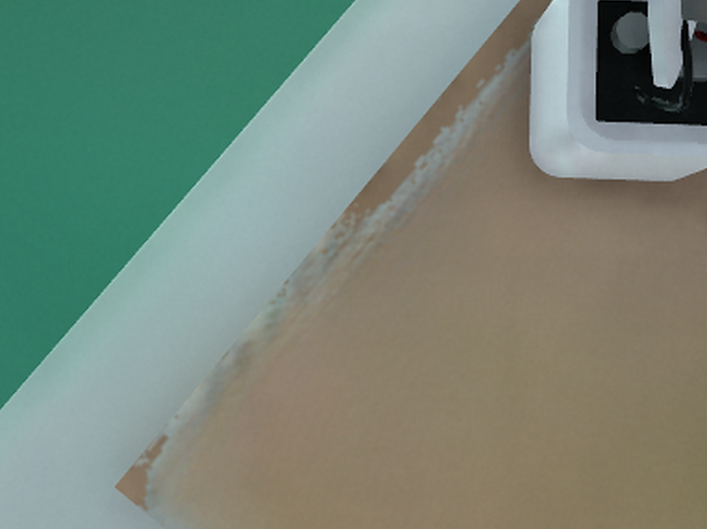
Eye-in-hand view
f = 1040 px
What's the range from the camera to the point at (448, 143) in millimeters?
It's about 191 mm away.

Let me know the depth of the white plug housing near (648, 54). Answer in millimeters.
166 mm from the camera.

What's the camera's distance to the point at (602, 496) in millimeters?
Estimated at 189 mm.

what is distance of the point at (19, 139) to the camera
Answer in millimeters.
Looks like 203 mm.

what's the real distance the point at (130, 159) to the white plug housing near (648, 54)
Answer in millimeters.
I get 99 mm.

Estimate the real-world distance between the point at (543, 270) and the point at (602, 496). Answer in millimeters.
43 mm

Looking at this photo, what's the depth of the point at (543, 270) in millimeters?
Roughly 190 mm from the viewpoint.

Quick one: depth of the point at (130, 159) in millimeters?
Depth: 203 mm.

